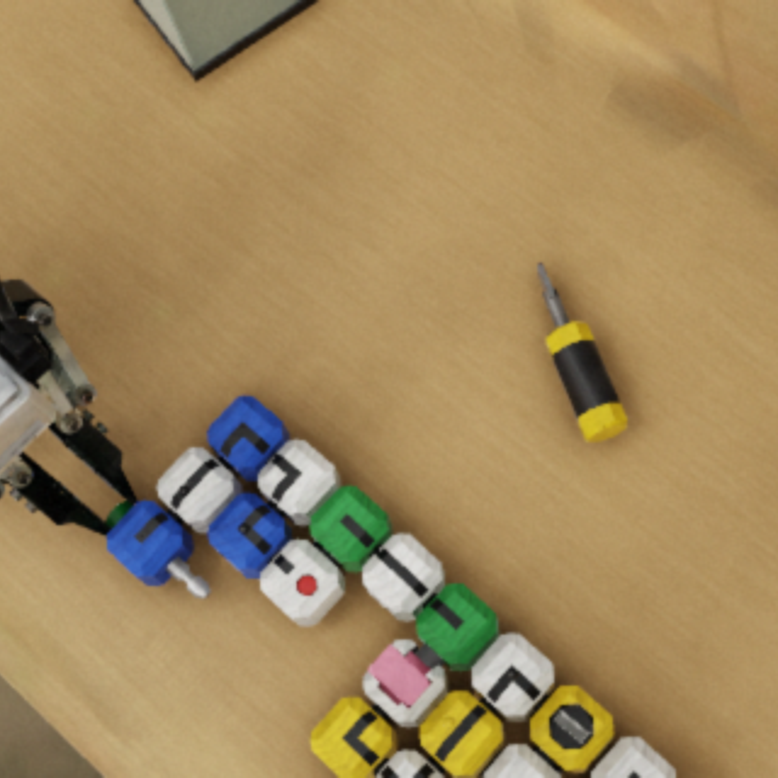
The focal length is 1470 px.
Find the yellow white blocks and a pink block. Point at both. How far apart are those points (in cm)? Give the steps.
Yellow white blocks: at (458, 745), depth: about 59.6 cm
Pink block: at (392, 674), depth: about 60.8 cm
Difference across the image: about 3.7 cm
Depth difference = 60.8 - 59.6 = 1.2 cm
Distance = sqrt(difference across the image^2 + depth difference^2) = sqrt(3.7^2 + 1.2^2) = 3.9 cm
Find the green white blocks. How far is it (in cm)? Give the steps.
Location: (441, 623)
Edge pixels: (380, 602), (430, 553)
Apparent size = sqrt((430 - 380)^2 + (602 - 553)^2) = 70 px
Real size: about 3.0 cm
Depth = focal length * real size / apparent size = 1470 * 3.0 / 70 = 63.0 cm
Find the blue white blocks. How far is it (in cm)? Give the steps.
Location: (261, 557)
Edge pixels: (174, 464), (327, 609)
Apparent size = sqrt((327 - 174)^2 + (609 - 464)^2) = 211 px
Real size: about 9.4 cm
Depth = focal length * real size / apparent size = 1470 * 9.4 / 211 = 65.5 cm
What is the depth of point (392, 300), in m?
0.69
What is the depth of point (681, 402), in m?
0.67
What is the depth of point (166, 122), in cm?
73.9
